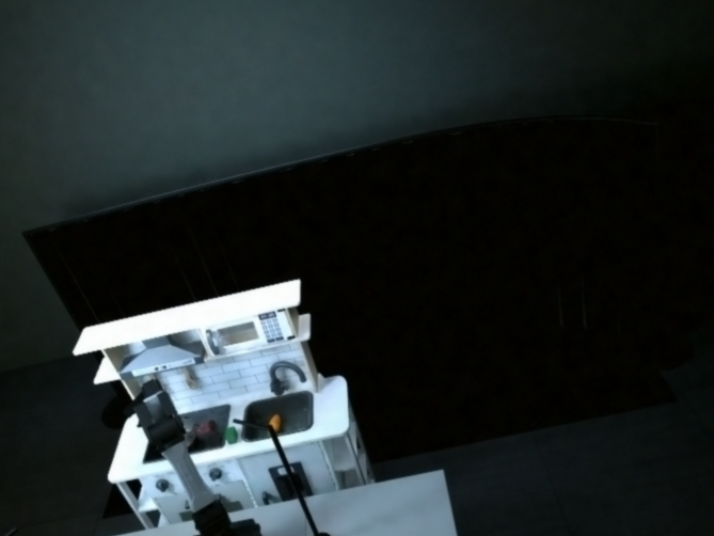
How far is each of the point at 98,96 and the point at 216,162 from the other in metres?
0.592

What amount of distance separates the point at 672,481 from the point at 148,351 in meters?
1.821

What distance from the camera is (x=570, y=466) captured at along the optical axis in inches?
95.03

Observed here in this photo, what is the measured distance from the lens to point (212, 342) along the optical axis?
2.024 m

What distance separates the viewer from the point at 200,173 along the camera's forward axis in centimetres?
319.1

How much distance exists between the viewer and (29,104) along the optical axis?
2961mm

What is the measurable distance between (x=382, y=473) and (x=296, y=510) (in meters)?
0.653

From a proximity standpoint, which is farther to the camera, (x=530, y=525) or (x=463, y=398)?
(x=463, y=398)

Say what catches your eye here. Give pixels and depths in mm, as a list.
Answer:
- microwave (270, 322): 2025 mm

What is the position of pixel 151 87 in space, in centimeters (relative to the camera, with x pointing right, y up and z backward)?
(-92.9, 81.6, -294.9)

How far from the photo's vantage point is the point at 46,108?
9.762ft

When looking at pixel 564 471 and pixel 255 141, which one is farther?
pixel 255 141

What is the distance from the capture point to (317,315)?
310.2 centimetres

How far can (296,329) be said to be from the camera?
81.16 inches

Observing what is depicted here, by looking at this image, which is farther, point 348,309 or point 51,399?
point 51,399

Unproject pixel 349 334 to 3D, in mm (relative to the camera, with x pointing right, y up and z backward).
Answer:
(-35, -319, -3146)

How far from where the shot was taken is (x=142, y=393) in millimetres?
2051

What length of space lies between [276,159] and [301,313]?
75.4 cm
